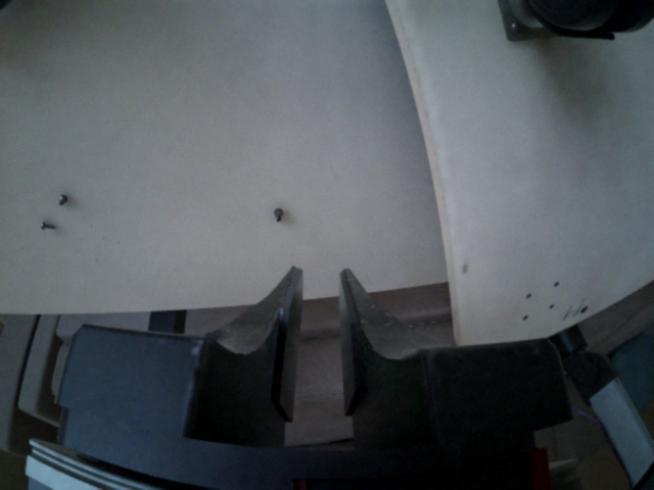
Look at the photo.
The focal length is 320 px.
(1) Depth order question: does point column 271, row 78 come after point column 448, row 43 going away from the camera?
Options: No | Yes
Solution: Yes
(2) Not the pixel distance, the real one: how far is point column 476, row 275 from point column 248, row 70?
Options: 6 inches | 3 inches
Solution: 6 inches
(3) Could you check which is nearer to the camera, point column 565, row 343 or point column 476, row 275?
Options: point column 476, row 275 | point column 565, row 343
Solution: point column 476, row 275
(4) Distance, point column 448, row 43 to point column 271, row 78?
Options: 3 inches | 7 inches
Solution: 3 inches
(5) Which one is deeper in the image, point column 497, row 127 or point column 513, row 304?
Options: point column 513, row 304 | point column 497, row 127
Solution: point column 513, row 304
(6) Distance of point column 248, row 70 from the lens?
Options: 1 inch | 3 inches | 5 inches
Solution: 5 inches
